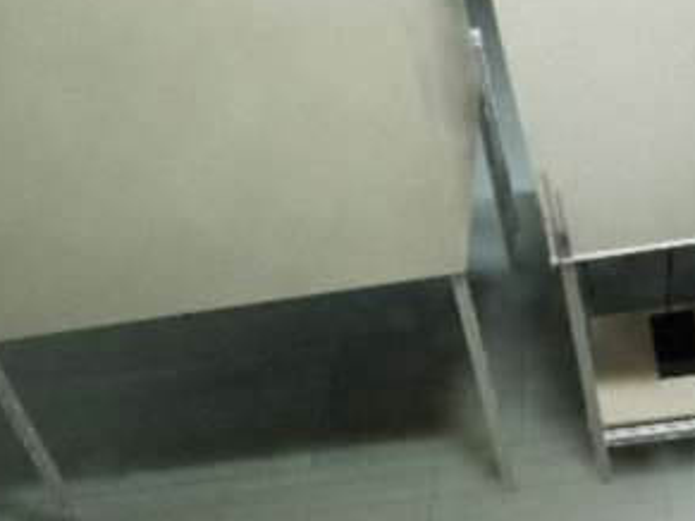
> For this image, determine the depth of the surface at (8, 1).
2.18 m
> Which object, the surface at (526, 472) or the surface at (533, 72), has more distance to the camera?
The surface at (526, 472)
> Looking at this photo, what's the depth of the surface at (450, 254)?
2.35 m
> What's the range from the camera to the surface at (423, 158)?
2.23 m
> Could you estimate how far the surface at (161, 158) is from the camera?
2.32 m
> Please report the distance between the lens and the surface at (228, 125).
2.26 m
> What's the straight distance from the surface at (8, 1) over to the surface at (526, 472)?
1.66 m
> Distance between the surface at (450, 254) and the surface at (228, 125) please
0.55 m
